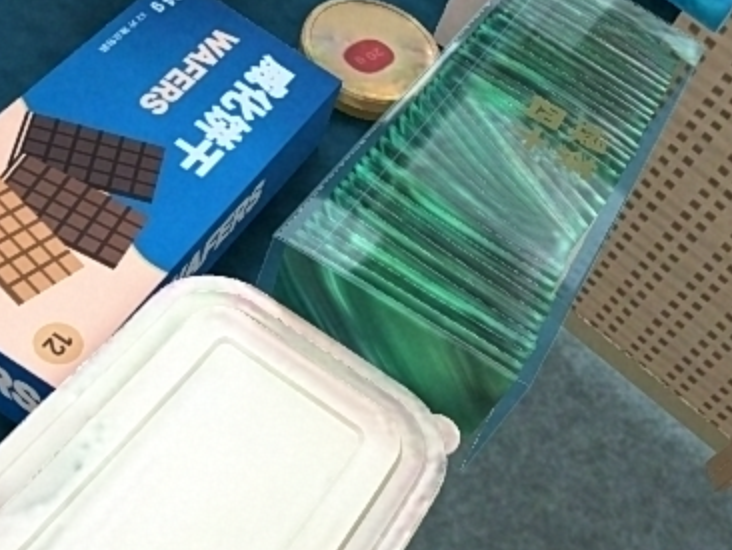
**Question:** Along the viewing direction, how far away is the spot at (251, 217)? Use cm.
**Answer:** 54.1

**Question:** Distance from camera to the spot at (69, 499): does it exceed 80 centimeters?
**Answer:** no

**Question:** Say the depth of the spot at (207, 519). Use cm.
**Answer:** 39.5

